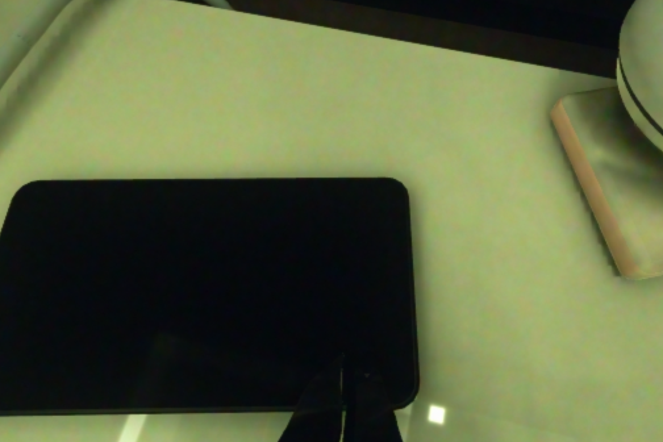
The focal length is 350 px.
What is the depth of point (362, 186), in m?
0.137
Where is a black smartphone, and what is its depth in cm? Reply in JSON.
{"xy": [251, 254], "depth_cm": 12.8}
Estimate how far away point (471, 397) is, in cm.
12.0
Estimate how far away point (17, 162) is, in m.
0.148
